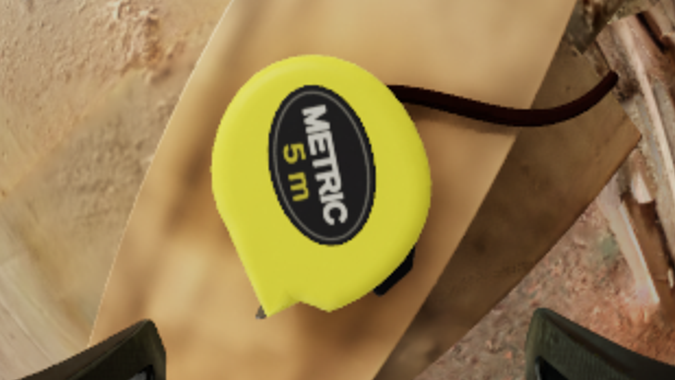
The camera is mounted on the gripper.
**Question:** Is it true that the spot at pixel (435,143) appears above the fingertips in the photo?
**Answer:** Yes.

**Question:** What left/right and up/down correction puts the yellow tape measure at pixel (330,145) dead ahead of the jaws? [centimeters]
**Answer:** The sideways and vertical offset from the gripper's axis to the yellow tape measure is 0.3 centimeters to the left and 3.4 centimeters up.

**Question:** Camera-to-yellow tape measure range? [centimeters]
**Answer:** The yellow tape measure sits 13.0 centimeters from the camera.

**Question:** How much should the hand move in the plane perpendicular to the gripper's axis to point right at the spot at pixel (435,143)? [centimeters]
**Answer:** In the plane perpendicular to the gripper's axis, the tool must move to align with the spot at pixel (435,143) by 3.9 centimeters to the right and 2.3 centimeters up.

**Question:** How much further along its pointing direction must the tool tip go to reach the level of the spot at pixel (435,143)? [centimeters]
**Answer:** Counting only the direction the gripper points, the spot at pixel (435,143) is ahead of the jaw tips by 8.7 centimeters.

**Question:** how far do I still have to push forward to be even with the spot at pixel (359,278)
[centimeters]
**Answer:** Projected onto the approach axis, the distance from the fingertips to the spot at pixel (359,278) comes to 4.1 centimeters.

